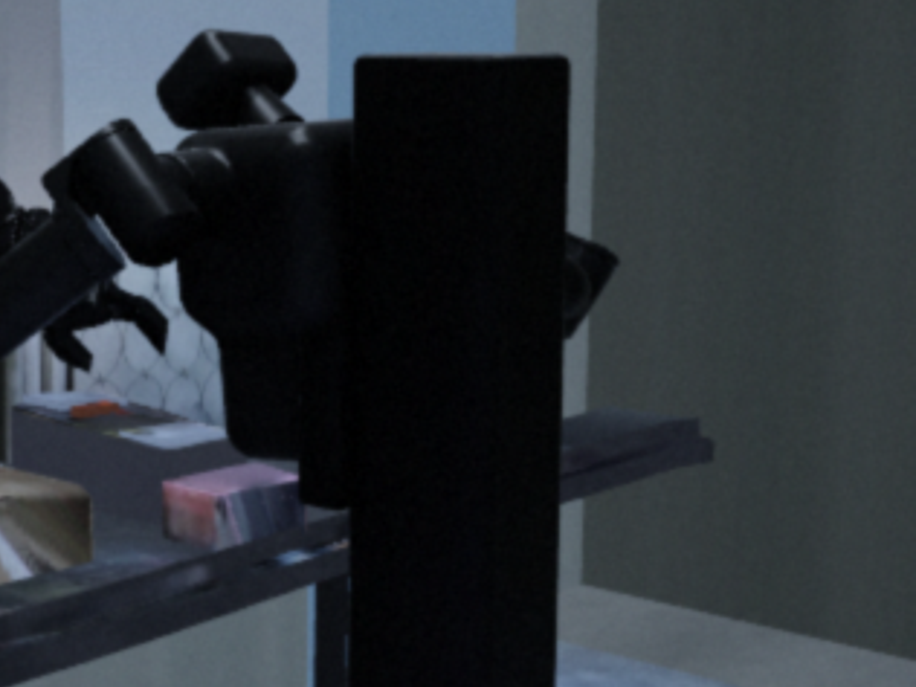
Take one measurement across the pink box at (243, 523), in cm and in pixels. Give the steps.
True span ≈ 18.4 cm
Edges: (162, 523), (306, 523)
Apparent span = 306 - 162 = 144 px
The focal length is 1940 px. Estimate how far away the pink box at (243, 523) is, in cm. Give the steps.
Distance from the camera = focal length · true span / apparent span = 1940 · 18.4 / 144 = 247.9 cm
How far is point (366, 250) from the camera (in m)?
2.002
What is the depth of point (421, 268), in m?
1.958
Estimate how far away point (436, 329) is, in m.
1.953
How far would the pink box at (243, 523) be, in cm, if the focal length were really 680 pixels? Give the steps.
Distance from the camera = focal length · true span / apparent span = 680 · 18.4 / 144 = 86.9 cm
